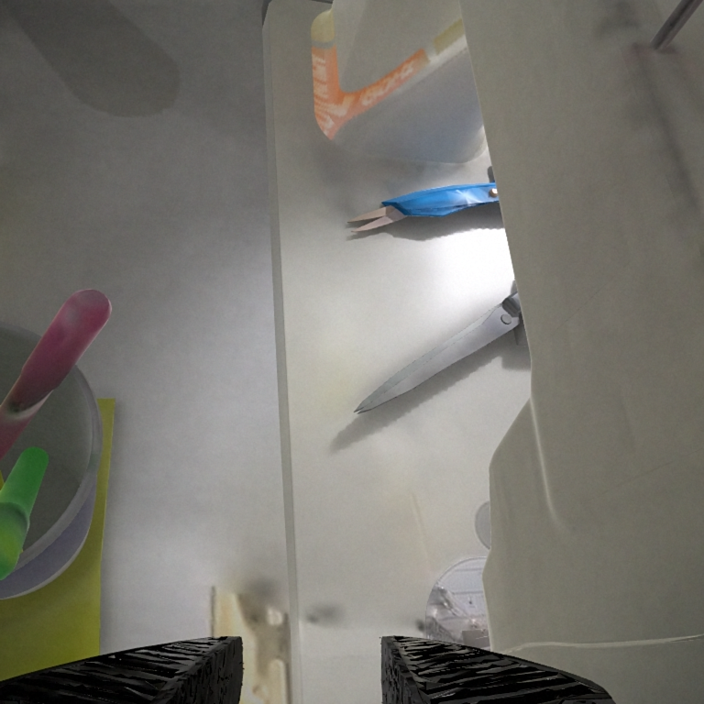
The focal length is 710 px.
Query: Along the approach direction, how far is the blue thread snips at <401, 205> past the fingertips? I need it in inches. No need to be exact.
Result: 10 inches
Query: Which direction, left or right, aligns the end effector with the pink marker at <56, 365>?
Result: left
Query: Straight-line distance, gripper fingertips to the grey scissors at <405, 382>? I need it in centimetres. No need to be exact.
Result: 22 centimetres
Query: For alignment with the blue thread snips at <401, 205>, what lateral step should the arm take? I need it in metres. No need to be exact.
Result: 0.04 metres right
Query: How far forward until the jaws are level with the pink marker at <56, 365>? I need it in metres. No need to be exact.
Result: 0.06 metres
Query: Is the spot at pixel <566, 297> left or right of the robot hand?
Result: right
